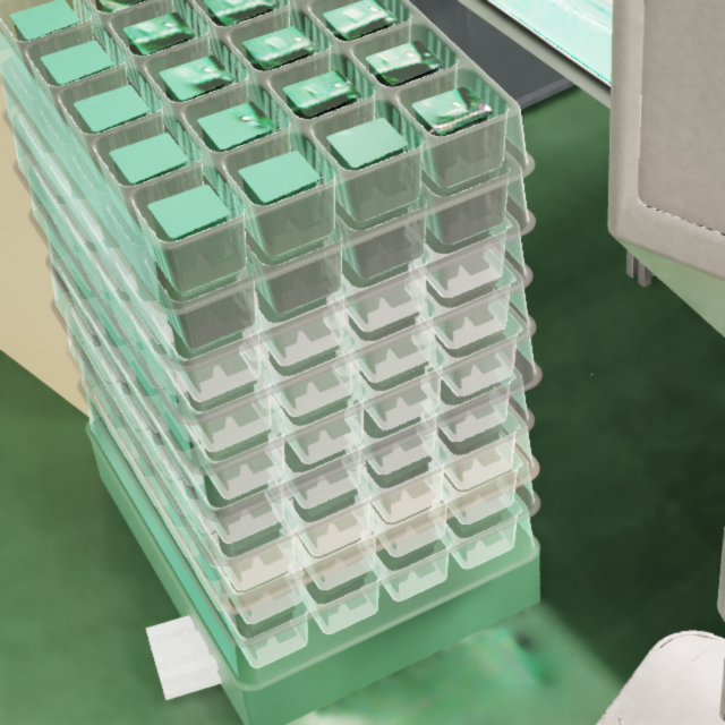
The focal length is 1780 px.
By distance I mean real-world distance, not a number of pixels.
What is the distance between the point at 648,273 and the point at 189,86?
979 millimetres

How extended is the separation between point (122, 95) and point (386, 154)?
0.277 m

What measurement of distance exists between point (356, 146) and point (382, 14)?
0.215m

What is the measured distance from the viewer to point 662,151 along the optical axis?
80.9 cm

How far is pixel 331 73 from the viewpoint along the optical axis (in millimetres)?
1694

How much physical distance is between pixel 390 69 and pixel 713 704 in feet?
2.233

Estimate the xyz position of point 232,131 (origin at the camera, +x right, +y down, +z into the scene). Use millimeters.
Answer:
(-120, -213, 1639)

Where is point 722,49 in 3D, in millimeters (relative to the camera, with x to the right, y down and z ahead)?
(152, -132, 752)

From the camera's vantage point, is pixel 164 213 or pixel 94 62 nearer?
pixel 164 213

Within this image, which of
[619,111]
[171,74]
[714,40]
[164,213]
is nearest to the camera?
[714,40]

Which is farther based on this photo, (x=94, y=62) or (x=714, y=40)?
(x=94, y=62)

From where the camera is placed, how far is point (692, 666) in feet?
5.698

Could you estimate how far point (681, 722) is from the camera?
1.692m

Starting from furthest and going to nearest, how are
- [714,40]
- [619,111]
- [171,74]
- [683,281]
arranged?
[171,74]
[683,281]
[619,111]
[714,40]

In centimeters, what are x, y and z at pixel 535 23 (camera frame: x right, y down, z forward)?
(16.3, -32.0, 167.6)

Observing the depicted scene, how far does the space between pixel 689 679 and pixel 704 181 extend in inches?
39.92

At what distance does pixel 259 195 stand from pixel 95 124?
0.661 feet

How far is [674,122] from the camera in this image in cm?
79.4

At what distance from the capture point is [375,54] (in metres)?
1.710

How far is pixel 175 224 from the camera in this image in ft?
5.079

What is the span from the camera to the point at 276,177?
158.5 cm

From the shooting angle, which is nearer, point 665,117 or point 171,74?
point 665,117

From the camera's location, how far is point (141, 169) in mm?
1609
